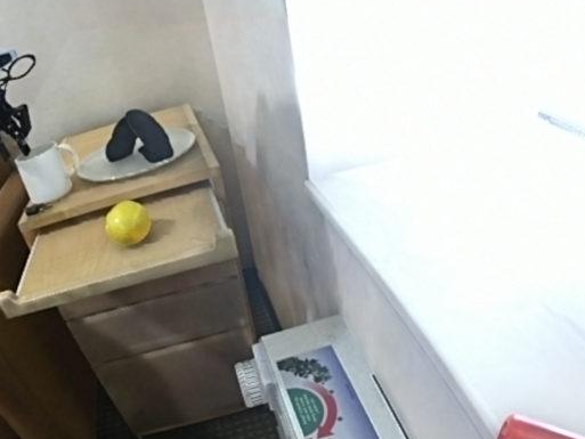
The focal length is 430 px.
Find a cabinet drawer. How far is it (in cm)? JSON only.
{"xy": [194, 307], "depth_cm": 90.6}
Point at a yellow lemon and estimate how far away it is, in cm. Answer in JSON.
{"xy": [124, 225], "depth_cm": 62.8}
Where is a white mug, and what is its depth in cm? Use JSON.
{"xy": [48, 169], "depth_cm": 75.5}
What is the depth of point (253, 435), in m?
1.12
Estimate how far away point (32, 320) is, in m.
0.87
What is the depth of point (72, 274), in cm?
63.4
